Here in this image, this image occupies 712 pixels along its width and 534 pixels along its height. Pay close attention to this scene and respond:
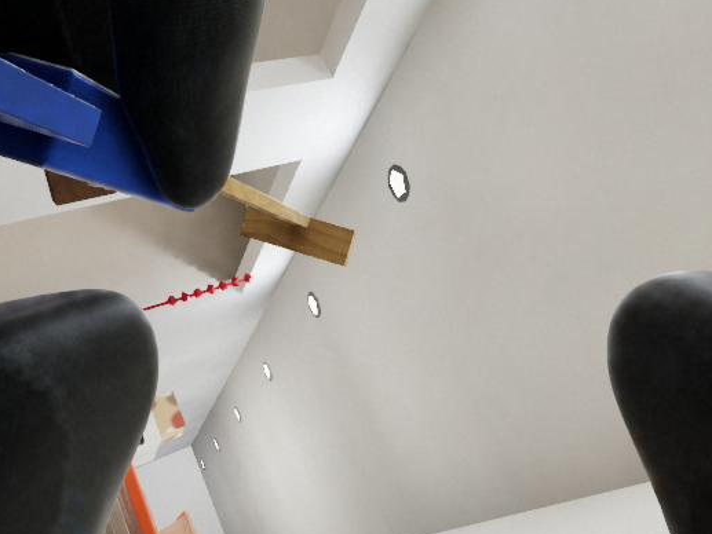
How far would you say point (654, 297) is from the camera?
62 mm

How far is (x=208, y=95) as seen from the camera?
11.5 cm

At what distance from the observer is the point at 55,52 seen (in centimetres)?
11.8

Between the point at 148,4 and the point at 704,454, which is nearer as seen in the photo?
the point at 704,454

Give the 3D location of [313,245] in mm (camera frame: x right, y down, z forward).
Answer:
(-17, -8, 261)

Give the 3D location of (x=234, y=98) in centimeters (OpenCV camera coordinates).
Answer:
(-2.2, -3.1, 12.4)

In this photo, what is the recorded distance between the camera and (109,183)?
12.0 centimetres

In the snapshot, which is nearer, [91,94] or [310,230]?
[91,94]

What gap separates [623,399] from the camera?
6.5cm

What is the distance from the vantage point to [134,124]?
0.382 feet

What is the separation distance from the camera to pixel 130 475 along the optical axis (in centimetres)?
168.7

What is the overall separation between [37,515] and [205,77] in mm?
80

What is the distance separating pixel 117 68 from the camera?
109 mm

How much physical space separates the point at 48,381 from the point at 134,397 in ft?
0.051

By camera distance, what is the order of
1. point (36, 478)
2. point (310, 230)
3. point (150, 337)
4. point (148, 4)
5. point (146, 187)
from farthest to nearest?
1. point (310, 230)
2. point (146, 187)
3. point (148, 4)
4. point (150, 337)
5. point (36, 478)

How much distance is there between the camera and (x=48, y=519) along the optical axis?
1.91 inches

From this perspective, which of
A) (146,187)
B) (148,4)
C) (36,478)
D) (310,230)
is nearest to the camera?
(36,478)

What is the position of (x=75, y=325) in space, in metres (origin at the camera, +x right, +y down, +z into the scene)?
(-0.023, 0.005, 0.057)

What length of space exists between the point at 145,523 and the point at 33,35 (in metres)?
1.735

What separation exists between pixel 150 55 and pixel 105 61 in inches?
1.24

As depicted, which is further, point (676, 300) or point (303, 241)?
point (303, 241)

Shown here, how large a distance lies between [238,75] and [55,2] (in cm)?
3.2

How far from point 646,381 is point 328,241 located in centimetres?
20.4
